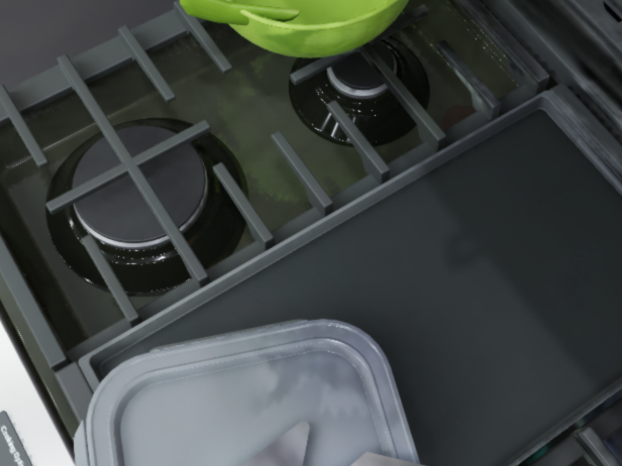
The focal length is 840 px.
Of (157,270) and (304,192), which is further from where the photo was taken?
(304,192)

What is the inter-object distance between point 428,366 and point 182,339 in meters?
0.18

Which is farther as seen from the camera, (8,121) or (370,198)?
(8,121)

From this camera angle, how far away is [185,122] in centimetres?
78.1

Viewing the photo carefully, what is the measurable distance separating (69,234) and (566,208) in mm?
415

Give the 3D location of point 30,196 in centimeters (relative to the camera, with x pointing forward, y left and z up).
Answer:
(74.6, 24.8, 3.3)

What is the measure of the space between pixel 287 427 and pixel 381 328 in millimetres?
125

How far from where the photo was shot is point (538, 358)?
2.075 ft

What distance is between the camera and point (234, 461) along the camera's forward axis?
21.08 inches

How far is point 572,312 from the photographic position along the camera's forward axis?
0.65 metres

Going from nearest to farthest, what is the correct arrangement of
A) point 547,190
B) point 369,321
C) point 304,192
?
1. point 369,321
2. point 547,190
3. point 304,192

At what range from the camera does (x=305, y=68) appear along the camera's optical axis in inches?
28.51

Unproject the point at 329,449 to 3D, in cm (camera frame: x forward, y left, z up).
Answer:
(54.5, -1.2, -13.8)

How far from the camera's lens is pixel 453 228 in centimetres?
67.6

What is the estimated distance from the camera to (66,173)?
2.429 ft

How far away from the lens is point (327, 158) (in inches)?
30.27

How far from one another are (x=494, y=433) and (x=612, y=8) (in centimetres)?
38.5
